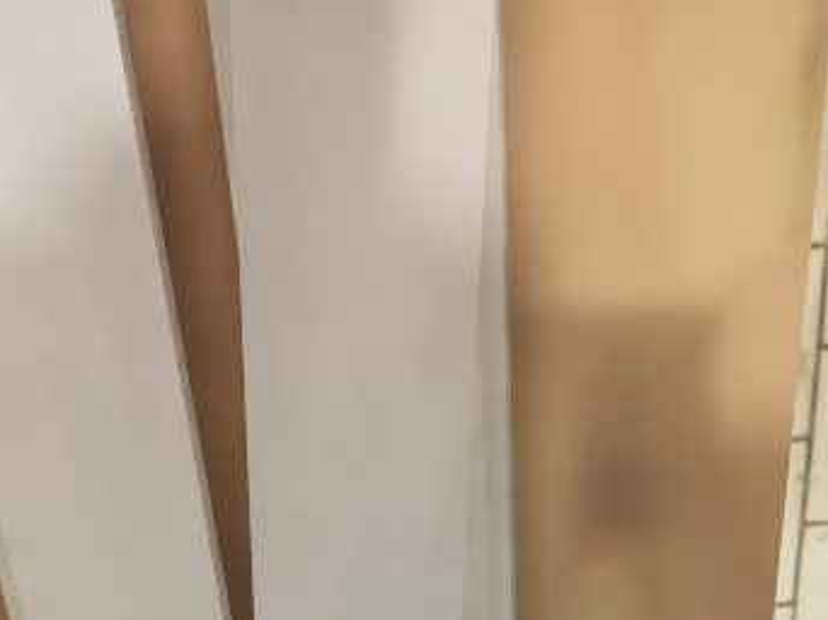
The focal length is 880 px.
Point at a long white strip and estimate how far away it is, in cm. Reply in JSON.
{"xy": [332, 255], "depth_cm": 9.8}
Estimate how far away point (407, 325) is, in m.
0.101
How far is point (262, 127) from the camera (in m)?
0.094
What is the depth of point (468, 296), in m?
0.100
